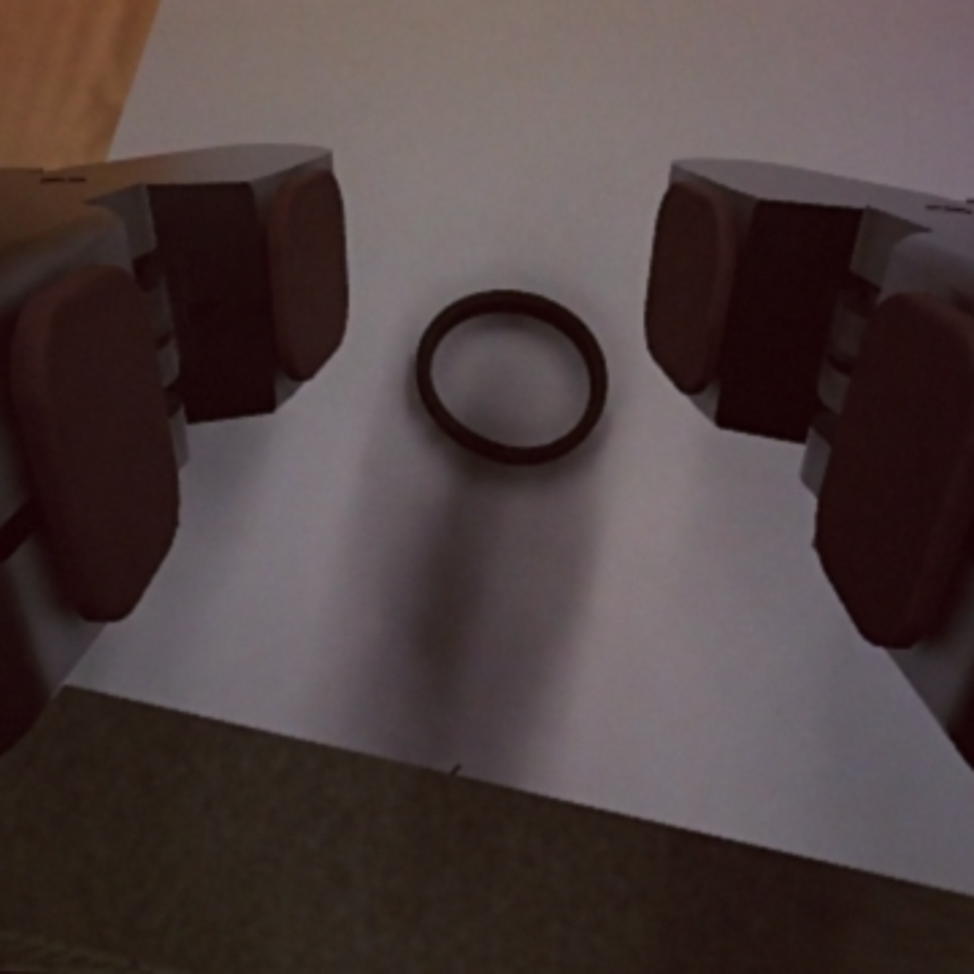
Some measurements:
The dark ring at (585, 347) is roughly 1.8 inches across.
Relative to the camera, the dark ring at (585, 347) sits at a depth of 7.5 inches.
